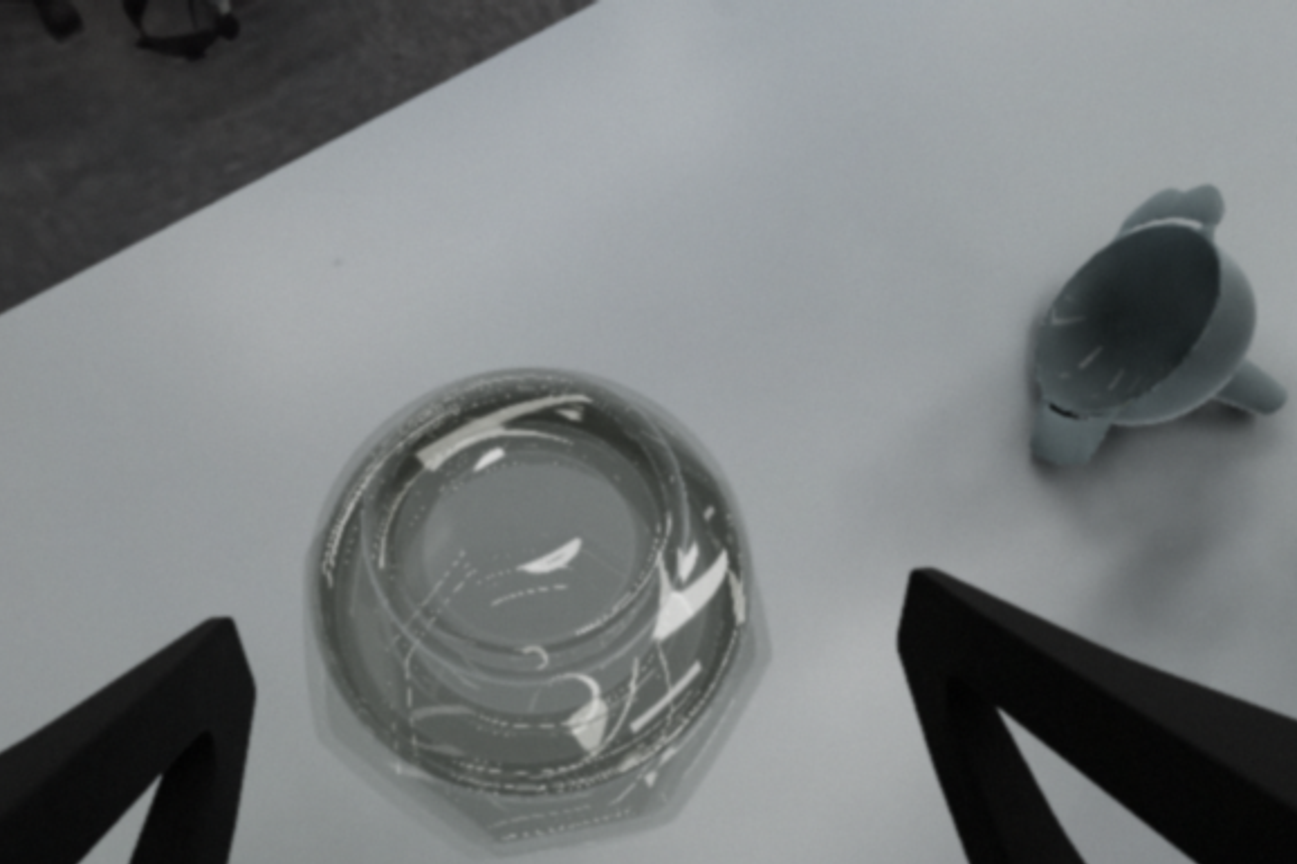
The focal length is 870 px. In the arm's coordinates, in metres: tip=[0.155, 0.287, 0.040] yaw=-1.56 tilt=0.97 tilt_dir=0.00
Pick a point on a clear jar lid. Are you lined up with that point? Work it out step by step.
Clear jar lid: at (589, 604)
Spot straight below the gripper: (574, 696)
Offset right in the picture: about 0.003 m
Offset up in the picture: about 0.012 m
Picture right, in the arm's axes = (cos(yaw), sin(yaw)) = (cos(-1.56), sin(-1.56)) = (0.011, -1.000)
Picture up, in the arm's axes = (-sin(yaw), cos(yaw)) = (1.000, 0.011)
Move = offset right * picture right + offset up * picture up = 0.003 * (0.011, -1.000) + 0.012 * (1.000, 0.011) = (0.012, -0.003) m
Target = tip + move = (0.155, 0.287) + (0.012, -0.003) = (0.167, 0.284) m
Distance to move = sqrt(0.012^2 + (-0.003)^2) = 0.012 m
Lined up (within 0.02 m)? 0.012 < 0.02, so yes
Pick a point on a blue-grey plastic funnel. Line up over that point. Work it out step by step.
Blue-grey plastic funnel: at (1141, 360)
Spot straight below the gripper: (574, 696)
Offset right in the picture: about 0.251 m
Offset up in the picture: about 0.144 m
Picture right, in the arm's axes = (cos(yaw), sin(yaw)) = (cos(-1.56), sin(-1.56)) = (0.011, -1.000)
Picture up, in the arm's axes = (-sin(yaw), cos(yaw)) = (1.000, 0.011)
Move = offset right * picture right + offset up * picture up = 0.251 * (0.011, -1.000) + 0.144 * (1.000, 0.011) = (0.147, -0.249) m
Target = tip + move = (0.155, 0.287) + (0.147, -0.249) = (0.302, 0.038) m
Distance to move = sqrt(0.147^2 + (-0.249)^2) = 0.289 m
Lined up before the move (within 0.02 m)? 0.289 >= 0.02, so no
